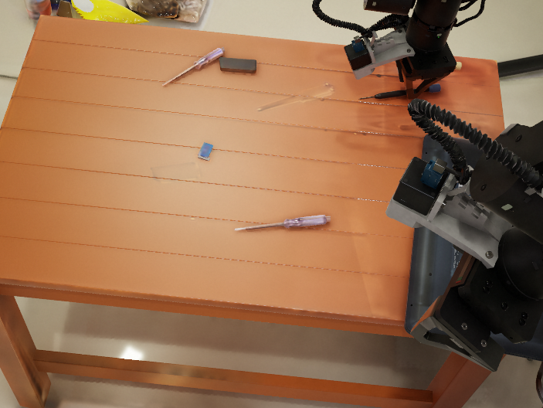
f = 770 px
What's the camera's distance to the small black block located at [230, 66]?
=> 1.193m
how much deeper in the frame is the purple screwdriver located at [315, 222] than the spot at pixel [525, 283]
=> 0.489m
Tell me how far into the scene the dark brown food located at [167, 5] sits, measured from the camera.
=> 1.840m
